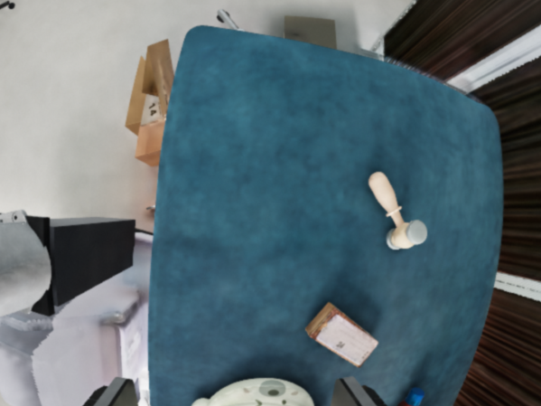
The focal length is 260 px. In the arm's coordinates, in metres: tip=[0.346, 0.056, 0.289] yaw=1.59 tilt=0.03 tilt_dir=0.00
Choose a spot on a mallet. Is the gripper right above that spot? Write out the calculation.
Mallet: pixel (378, 180)
Spot straight below the gripper: (233, 267)
Gap right in the image ≈ 0.207 m
Gap up in the image ≈ 0.122 m
Image right, in the arm's axes = (cos(yaw), sin(yaw)) = (cos(1.59), sin(1.59)) = (-0.019, 1.000)
Image up, in the arm's axes = (-sin(yaw), cos(yaw)) = (-1.000, -0.019)
Move = gap right · image right + gap up · image up = 0.207 · (-0.019, 1.000) + 0.122 · (-1.000, -0.019) = (-0.126, 0.205) m
New position = tip + move = (0.346, 0.056) + (-0.126, 0.205) = (0.220, 0.261) m
Distance to move = √((-0.126)² + 0.205²) = 0.241 m
Lined up (within 0.02 m)? 0.241 ≥ 0.02, so no
